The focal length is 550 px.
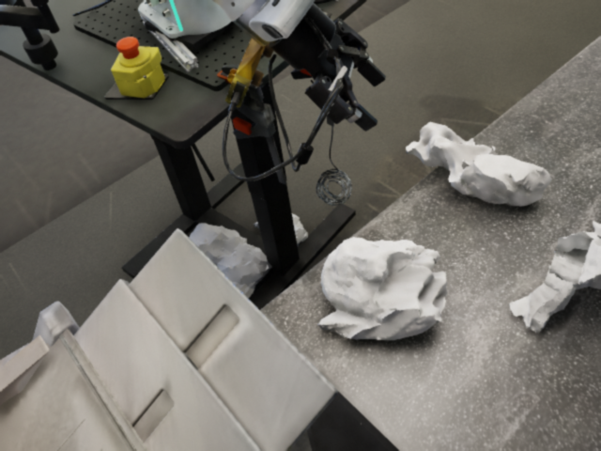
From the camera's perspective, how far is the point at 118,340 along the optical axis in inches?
25.95

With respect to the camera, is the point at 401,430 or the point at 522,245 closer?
the point at 401,430

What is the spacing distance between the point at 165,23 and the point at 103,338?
2.302 feet

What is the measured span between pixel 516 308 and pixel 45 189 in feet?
6.367

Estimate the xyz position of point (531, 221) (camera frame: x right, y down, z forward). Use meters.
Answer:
(0.305, -0.006, 0.724)

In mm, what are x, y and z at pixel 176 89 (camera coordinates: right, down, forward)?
(-237, -259, 1048)

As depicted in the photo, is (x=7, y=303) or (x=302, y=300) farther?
(x=7, y=303)

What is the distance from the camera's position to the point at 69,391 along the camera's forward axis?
25.76 inches

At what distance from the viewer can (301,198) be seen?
1.950 metres

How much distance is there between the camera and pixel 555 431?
55.3 cm

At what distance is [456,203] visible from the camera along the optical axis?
2.482 feet

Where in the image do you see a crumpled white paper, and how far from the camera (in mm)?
(474, 173), 715 mm

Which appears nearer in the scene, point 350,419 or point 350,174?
point 350,419

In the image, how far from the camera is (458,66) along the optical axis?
234.8 centimetres

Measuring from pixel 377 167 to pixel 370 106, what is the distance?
0.349m

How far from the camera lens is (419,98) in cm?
223.9

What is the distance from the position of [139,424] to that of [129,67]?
65.1 cm

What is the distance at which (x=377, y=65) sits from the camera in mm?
2404

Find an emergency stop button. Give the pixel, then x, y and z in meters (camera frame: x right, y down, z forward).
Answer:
[139, 63], at (-0.292, -0.294, 0.997)
